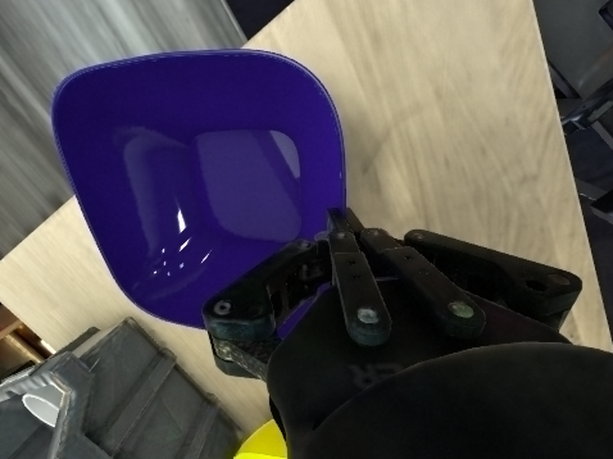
[request] What's the left-right separation from the fingertips to the grey plastic bin located at column 128, row 439? Use centimetres. Answer in JSON. Use signs: + is right.
[reply] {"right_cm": -23.8}
[request] How far forward until the jaws are level with the grey plastic bin located at column 128, row 439? Use centimetres. Answer in JSON.
[reply] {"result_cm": 5.2}
[request] What up/down adjustment of the end effector, in its own frame, centers it on the grey plastic bin located at column 128, row 439? Use centimetres. Answer in JSON. Use signs: + is down.
[reply] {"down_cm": 32.5}
